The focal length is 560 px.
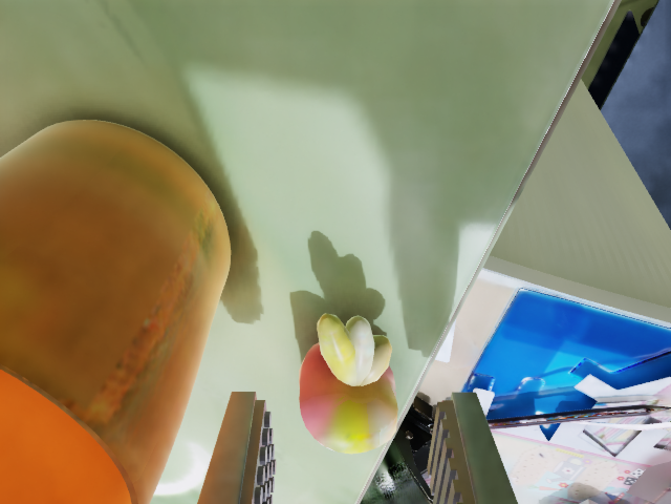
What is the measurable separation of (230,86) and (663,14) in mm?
1123

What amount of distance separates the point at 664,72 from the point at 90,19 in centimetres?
117.2

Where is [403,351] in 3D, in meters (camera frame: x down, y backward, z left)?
(0.023, -0.131, -0.016)

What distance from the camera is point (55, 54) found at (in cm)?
10.1

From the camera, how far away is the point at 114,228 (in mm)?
82

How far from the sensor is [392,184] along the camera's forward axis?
0.11 metres

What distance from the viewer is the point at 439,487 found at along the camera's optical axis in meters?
0.11

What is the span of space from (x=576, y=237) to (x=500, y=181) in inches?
17.54

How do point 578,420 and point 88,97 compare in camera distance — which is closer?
point 88,97

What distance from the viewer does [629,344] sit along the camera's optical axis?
396 millimetres

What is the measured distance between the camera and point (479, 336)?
0.42 metres

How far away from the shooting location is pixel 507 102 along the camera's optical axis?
9.3 cm

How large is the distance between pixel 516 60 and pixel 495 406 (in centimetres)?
41.3

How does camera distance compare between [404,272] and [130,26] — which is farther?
[404,272]

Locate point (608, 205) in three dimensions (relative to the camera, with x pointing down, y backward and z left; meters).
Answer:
(-0.048, -0.572, -0.281)

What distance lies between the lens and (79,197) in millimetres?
83
